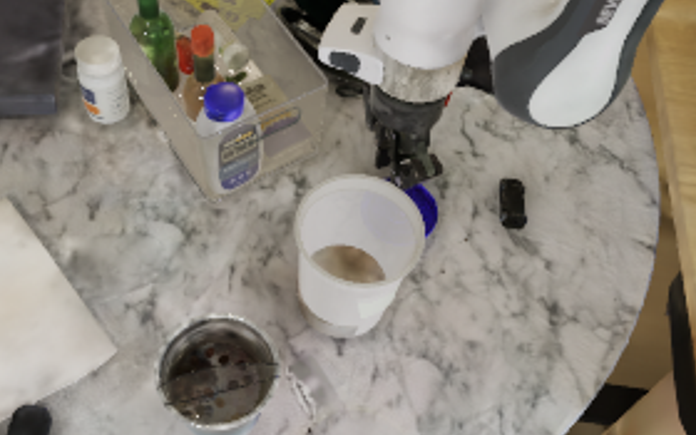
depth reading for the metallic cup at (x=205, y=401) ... 0.628 m
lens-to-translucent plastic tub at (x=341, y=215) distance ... 0.778 m
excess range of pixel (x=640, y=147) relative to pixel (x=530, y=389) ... 0.174 m
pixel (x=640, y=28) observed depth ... 0.552 m
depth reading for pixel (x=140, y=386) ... 0.753 m
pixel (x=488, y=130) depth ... 0.958 m
